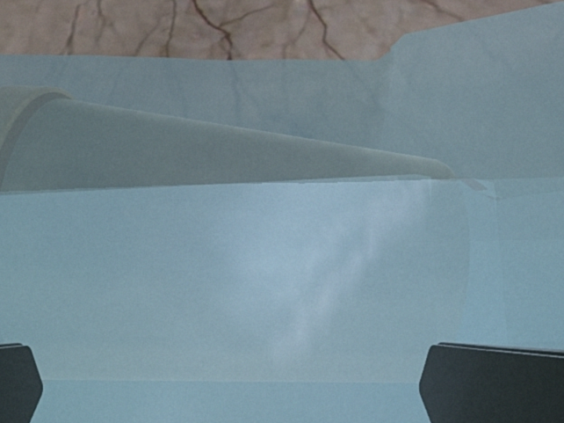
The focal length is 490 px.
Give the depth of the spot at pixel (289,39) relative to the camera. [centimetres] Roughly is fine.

25 cm.

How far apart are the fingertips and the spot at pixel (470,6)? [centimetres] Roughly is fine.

25 cm.

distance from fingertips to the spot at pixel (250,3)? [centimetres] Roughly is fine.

23 cm.

